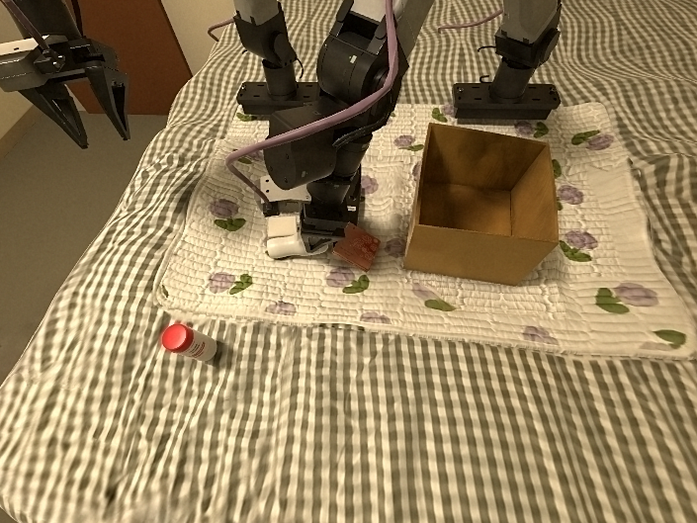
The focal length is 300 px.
Input: For point (142, 311) and the brown cardboard box near (489, 204), whose distance to the camera is larger? Answer in a sentence.
Output: My answer is the brown cardboard box near (489, 204).
Input: Does point (524, 156) or point (349, 17) sit farther from the camera? Tell me briefly.
Output: Looks like point (524, 156).
Input: Compare the depth of point (312, 13) and point (205, 471); which is closer to the camera? Answer in a sentence.
Output: I'd say point (205, 471).
Input: camera to point (203, 63) distance pls
Measure in centimetres. Answer in a sentence.
Output: I'd estimate 185.4 centimetres.
Input: depth from camera for point (519, 115)
Measure in centimetres. Tell me briefly.
Output: Looks like 67.3 centimetres.
Input: Point (205, 471) to the brown cardboard box near (489, 204), how far, in centimetres? Tell me briefly.
Output: About 62.6 centimetres.
Input: How far do you reckon point (142, 311) is from point (524, 156), in centimetres? Tell me briefly.
Output: About 66.5 centimetres.
